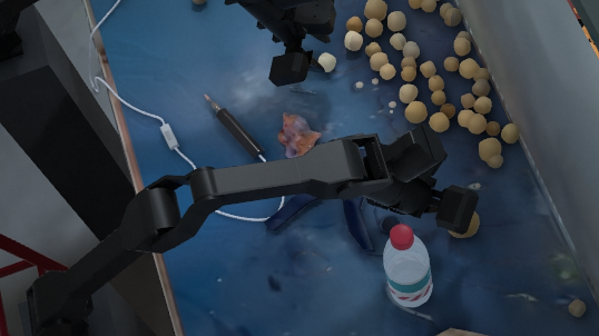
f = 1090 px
- Of the jagged orange pink scrap at (296,130) and the clear water bottle at (413,278), which one is farther from the camera?
A: the clear water bottle
B: the jagged orange pink scrap
- B
- Give the depth of the spot at pixel (32,95) relative to the camera.
A: 398 centimeters
B: 50 centimeters
C: 199 centimeters
D: 99 centimeters
- C
- Give the depth of the spot at pixel (114,186) relative to the camera.
A: 386 centimeters
B: 236 centimeters
- B
- depth check: the spot at pixel (146,290) beyond the spot at pixel (302,206)?
A: Yes
B: No
- A
- The clear water bottle at (413,278) to the jagged orange pink scrap at (296,130), how far?
A: 14 centimeters
B: 61 centimeters
C: 23 centimeters
D: 37 centimeters
- D
- Of the spot at pixel (473,200) and the spot at pixel (297,146), which lies nearer to the camera?
A: the spot at pixel (473,200)
B: the spot at pixel (297,146)
- A
- The spot at pixel (58,282) — depth?
A: 47 centimeters
B: 157 centimeters
C: 86 centimeters
- B
